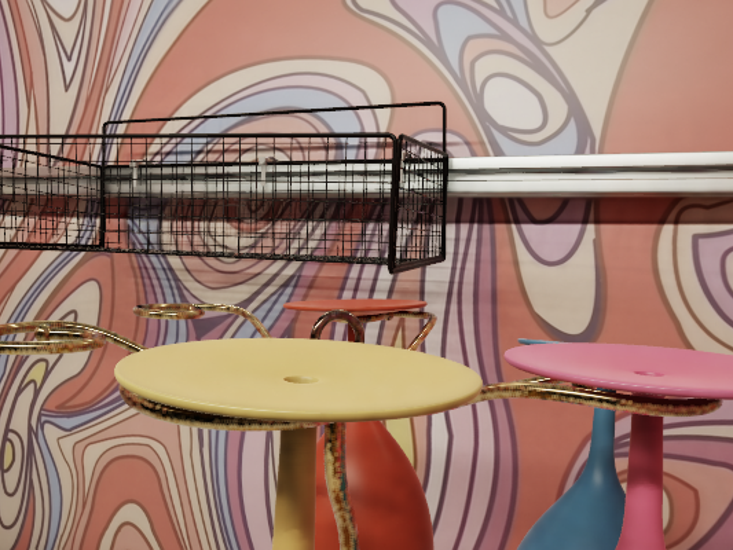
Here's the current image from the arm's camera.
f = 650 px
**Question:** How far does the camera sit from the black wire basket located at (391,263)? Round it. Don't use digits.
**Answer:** sixteen inches

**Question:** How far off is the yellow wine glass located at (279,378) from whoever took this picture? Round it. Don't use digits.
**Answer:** five inches

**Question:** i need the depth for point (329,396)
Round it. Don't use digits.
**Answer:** five inches

